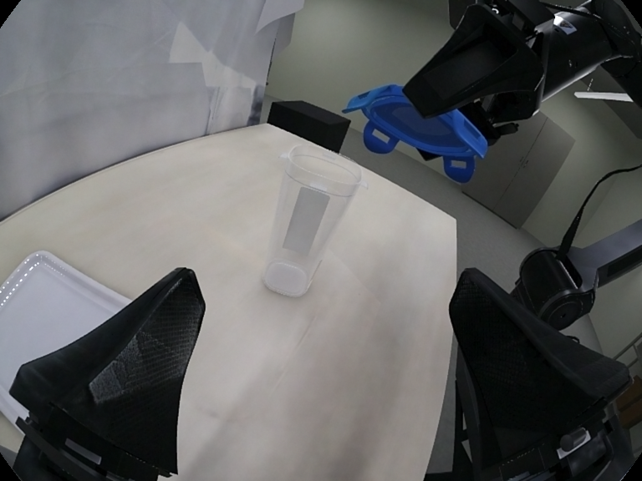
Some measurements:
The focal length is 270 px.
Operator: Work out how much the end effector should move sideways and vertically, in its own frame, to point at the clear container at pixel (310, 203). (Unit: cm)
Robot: left by 1.2, down by 3.0
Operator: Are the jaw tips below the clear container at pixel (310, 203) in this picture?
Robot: yes
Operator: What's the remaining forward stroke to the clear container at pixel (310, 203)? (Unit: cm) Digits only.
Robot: 14.6
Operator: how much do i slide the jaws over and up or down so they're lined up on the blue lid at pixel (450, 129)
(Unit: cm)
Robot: right by 8.1, up by 4.9
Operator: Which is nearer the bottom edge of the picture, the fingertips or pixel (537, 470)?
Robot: pixel (537, 470)
